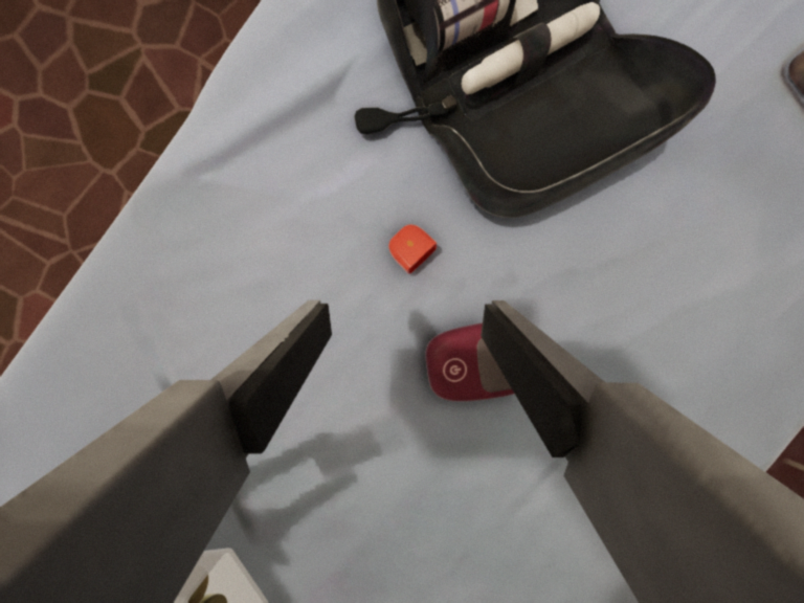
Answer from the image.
> How wide do my fingers need to spread to hold the red cap @ (412, 241)?
(A) 0.03 meters
(B) 0.05 meters
(C) 0.10 meters
A
> distance from camera to the red cap @ (412, 241)?
(A) 0.04 meters
(B) 0.32 meters
(C) 0.16 meters
(D) 0.08 meters
C
